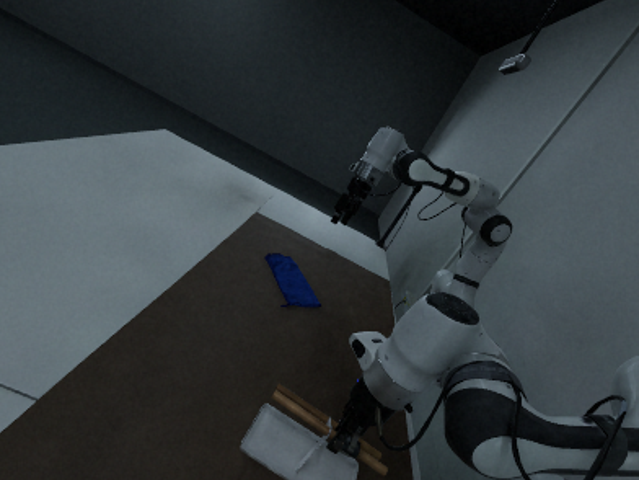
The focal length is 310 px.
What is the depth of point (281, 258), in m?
1.282
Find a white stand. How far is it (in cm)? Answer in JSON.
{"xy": [286, 440], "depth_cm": 63.1}
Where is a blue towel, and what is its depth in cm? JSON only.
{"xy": [287, 271], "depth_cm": 124.2}
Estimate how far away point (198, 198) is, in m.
1.395
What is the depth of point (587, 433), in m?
0.319
